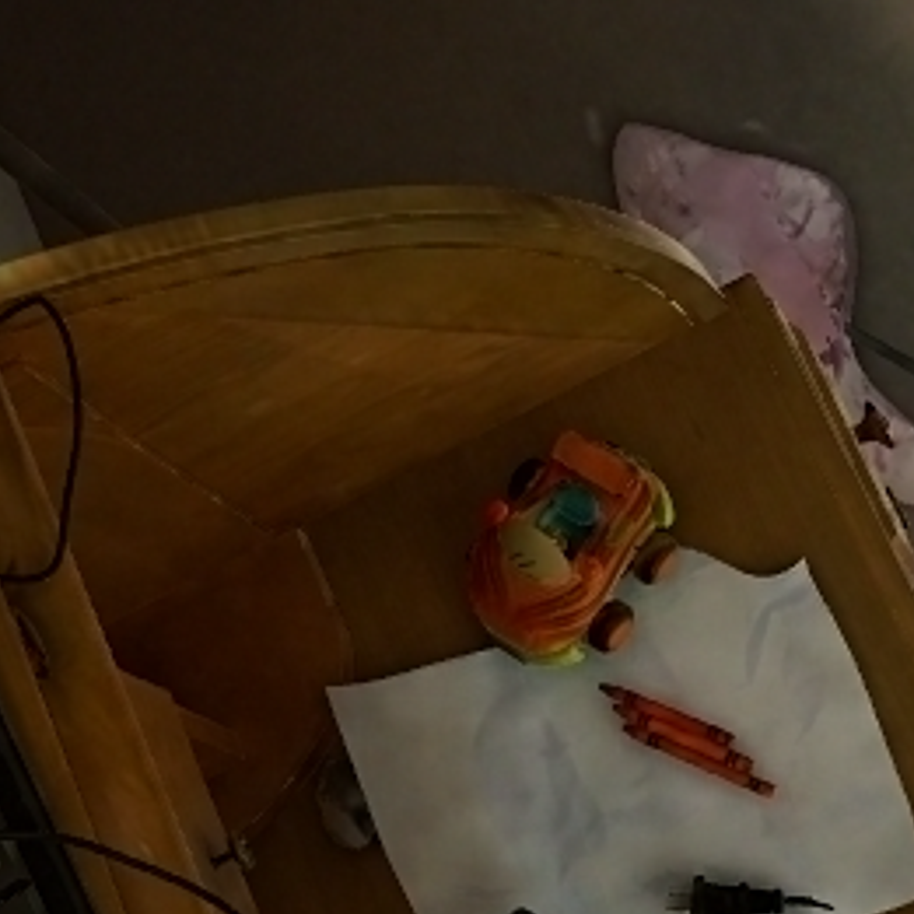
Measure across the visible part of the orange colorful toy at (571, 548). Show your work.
True size ≈ 12.9 cm
Endpoints: (508, 653), (630, 453)
Size in the image = √((630 − 508)² + (653 − 453)²) = 234 px
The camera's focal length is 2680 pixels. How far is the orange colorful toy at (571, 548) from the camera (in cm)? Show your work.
Distance from the camera = focal length × true size / size in the image = 2680 × 12.9 / 234 = 147.7 cm
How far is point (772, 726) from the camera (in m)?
1.430
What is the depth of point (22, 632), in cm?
107.8
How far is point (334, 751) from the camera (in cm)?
147.3
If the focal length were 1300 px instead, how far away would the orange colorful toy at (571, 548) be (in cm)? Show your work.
Distance from the camera = focal length × true size / size in the image = 1300 × 12.9 / 234 = 71.7 cm
